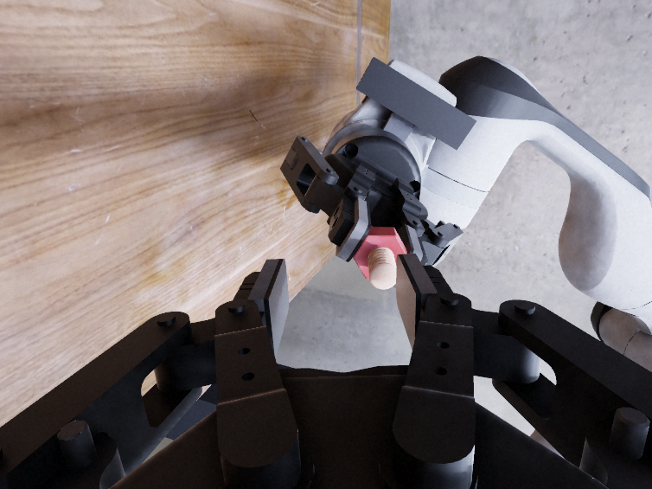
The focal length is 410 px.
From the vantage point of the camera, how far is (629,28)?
792 millimetres

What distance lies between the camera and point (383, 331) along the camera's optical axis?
121.8 cm

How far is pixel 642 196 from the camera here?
0.422 m

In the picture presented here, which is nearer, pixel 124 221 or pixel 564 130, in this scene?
pixel 124 221

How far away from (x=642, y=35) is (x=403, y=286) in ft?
3.147

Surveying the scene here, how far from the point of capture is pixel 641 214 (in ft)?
1.388

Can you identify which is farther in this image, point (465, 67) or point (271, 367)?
point (465, 67)

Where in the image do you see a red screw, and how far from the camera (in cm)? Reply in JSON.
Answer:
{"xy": [387, 241], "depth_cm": 18.8}

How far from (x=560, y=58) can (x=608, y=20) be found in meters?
0.096

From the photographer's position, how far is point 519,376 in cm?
10.9

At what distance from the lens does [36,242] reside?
258 millimetres

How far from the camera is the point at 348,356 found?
1.295 meters

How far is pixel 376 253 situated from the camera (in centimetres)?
18.2

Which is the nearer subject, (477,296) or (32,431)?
(32,431)

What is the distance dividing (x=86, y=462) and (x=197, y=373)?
3.8 centimetres

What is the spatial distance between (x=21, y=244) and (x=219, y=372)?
23.6 centimetres

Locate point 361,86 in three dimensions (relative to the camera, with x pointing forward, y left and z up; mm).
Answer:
(303, -26, 116)

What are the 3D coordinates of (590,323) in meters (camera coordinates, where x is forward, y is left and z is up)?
(0.994, -0.640, -0.191)
